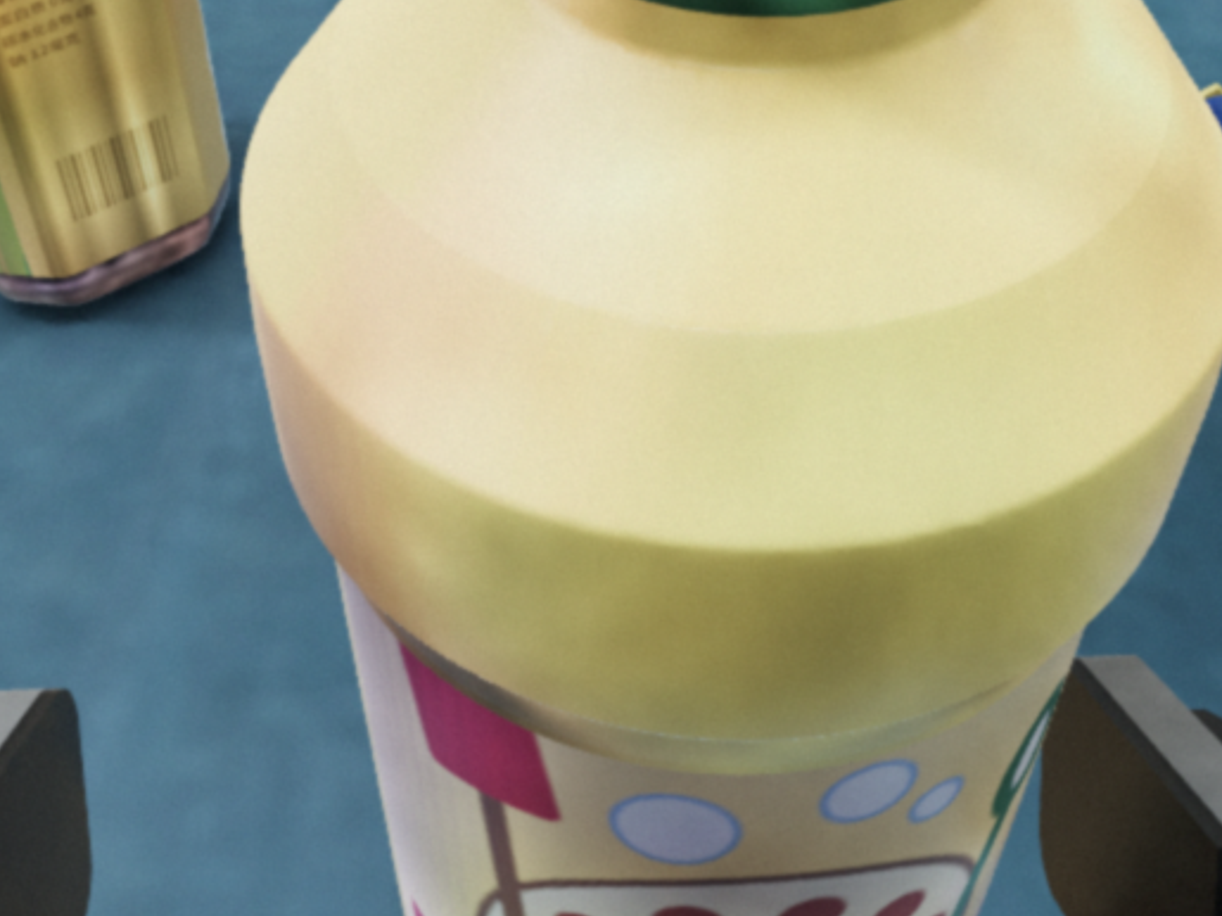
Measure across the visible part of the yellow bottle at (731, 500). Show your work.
Actual span ≈ 4.9 cm
Endpoints: (292, 483), (1164, 518)
Span in the image = √((1164 - 292)² + (518 - 483)²) = 873 px
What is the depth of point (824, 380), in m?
0.080
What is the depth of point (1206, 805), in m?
0.114
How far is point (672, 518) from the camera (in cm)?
8.1
